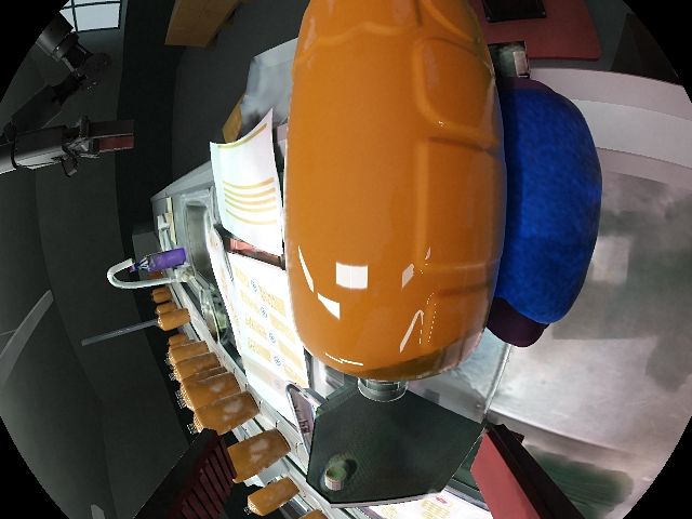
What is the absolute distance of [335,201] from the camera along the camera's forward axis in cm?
6.6

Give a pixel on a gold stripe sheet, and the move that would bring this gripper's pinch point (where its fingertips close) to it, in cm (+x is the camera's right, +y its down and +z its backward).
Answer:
[238,187], offset (-16.8, -17.5, -29.2)

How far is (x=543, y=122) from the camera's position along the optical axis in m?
0.068

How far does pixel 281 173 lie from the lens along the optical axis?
0.973 feet

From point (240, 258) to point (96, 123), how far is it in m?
0.319

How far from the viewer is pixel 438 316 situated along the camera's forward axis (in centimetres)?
6.6

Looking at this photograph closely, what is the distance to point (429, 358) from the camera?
71mm

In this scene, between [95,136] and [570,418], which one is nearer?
[570,418]

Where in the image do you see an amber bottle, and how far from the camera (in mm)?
(394, 229), 62 mm

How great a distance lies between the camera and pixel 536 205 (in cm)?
7.9

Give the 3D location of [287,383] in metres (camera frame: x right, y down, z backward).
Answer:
(-0.061, 0.128, -0.246)

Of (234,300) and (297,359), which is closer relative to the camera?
(297,359)

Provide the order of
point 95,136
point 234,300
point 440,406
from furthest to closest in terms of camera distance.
point 234,300 > point 95,136 > point 440,406

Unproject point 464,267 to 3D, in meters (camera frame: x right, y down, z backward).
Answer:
(0.032, 0.002, -0.065)

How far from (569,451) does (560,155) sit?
0.213m

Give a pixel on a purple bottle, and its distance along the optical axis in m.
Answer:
[172,256], 0.860 m

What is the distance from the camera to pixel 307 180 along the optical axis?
0.071 metres

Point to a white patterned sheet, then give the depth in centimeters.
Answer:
(261, 371), 44.8 centimeters

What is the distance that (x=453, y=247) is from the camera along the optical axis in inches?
2.43

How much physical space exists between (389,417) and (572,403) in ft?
0.454

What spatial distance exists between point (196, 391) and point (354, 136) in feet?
2.519
